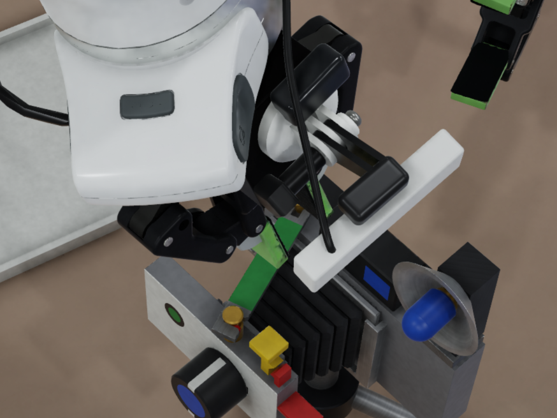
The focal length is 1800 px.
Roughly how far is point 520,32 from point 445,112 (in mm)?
148

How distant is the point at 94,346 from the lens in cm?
114.6

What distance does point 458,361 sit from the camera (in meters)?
0.933

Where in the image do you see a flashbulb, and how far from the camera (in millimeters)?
(421,322), 872 millimeters

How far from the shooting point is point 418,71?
1.282 metres

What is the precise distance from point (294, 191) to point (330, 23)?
0.446ft

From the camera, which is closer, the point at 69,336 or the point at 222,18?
the point at 222,18

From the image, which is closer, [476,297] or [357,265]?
[476,297]

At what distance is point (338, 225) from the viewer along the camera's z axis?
0.689m

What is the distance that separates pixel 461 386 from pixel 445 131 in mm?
293

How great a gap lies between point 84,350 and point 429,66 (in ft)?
1.090

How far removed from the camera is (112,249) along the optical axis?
1187 mm

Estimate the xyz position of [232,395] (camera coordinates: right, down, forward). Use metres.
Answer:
(-0.024, 0.099, 0.953)

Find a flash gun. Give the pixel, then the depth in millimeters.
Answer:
(460, 279), 878 millimeters

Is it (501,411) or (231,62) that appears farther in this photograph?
(501,411)

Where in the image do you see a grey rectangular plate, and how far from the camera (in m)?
(250, 355), 0.945 m

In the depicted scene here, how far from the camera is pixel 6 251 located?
117.7 cm

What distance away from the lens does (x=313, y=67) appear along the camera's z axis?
70.1cm

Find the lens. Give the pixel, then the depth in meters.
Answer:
(213, 390), 0.947 meters

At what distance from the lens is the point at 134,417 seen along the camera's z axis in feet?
3.675

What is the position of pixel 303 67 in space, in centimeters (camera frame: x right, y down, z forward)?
(1.0, -5.5, 70.2)
